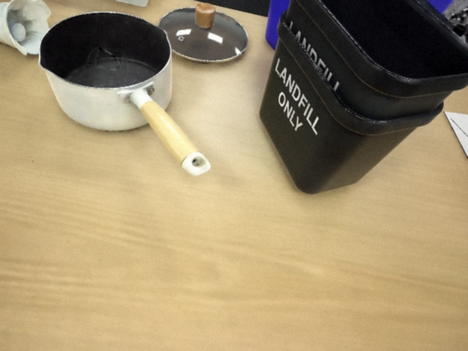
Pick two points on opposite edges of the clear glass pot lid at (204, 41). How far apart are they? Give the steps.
Actual size ~ 10.6 cm
Endpoints: (195, 5), (211, 64)
Size in pixels = sqrt((211 - 195)**2 + (64 - 5)**2) = 61 px
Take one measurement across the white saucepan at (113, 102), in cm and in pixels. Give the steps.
Actual size ~ 14.2 cm
Endpoints: (70, 117), (171, 83)
Size in pixels = sqrt((171 - 70)**2 + (117 - 83)**2) = 107 px
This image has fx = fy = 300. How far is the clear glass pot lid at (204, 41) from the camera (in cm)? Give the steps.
Depth = focal length * actual size / size in pixels = 300 * 10.6 / 61 = 52.1 cm
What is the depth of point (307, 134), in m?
0.35
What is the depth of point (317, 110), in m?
0.32
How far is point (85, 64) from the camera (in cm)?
47.7
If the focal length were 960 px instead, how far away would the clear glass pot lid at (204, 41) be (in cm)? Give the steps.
Depth = focal length * actual size / size in pixels = 960 * 10.6 / 61 = 166.8 cm
